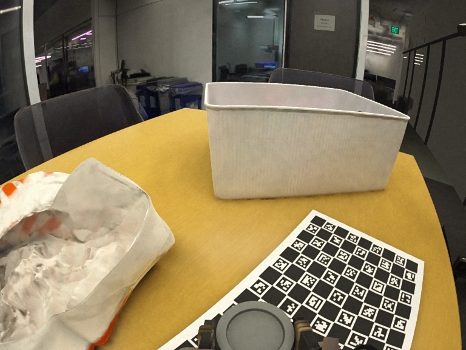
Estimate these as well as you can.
<question>I need the distance between the fingertips and the white plastic basket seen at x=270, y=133. Reply in plain English.</question>
<answer>Roughly 26.5 cm.</answer>
